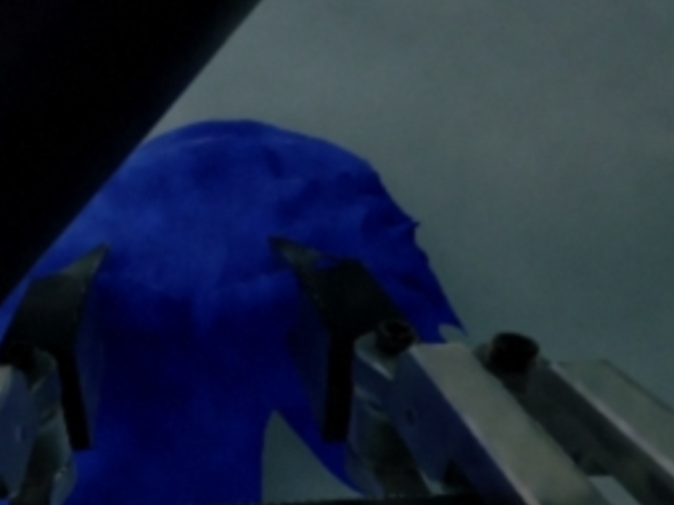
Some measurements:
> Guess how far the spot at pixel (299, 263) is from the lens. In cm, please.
10.7 cm.
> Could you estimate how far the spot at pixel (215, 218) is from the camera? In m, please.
0.135 m.
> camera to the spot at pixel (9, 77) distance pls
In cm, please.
5.6 cm.
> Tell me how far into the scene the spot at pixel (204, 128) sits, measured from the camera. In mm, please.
161 mm.
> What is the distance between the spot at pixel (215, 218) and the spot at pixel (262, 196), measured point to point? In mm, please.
14 mm.
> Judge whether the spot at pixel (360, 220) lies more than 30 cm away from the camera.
No.
